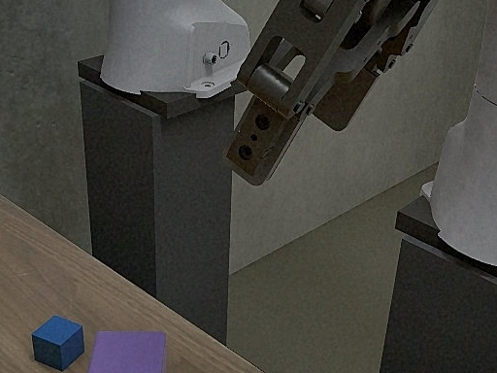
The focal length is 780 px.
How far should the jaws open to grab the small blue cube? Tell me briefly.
About 40mm.
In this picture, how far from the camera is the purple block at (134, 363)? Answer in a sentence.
Its depth is about 448mm.
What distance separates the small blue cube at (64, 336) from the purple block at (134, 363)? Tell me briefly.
Estimated: 124mm.
